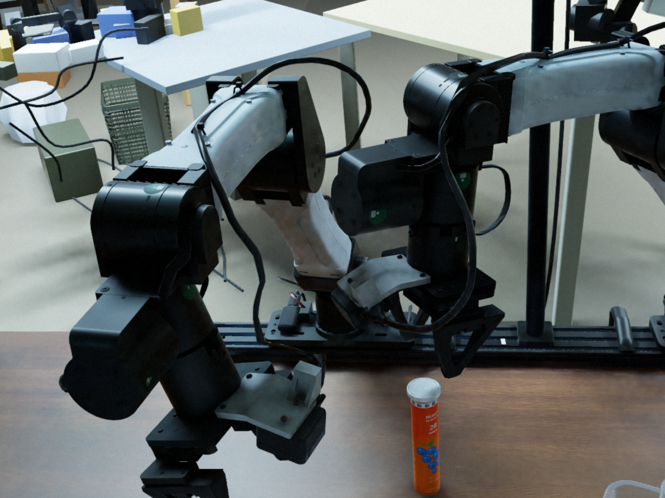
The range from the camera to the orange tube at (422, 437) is 880 millimetres.
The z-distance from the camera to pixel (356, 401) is 1068 millimetres.
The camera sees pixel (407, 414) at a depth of 1039 millimetres.
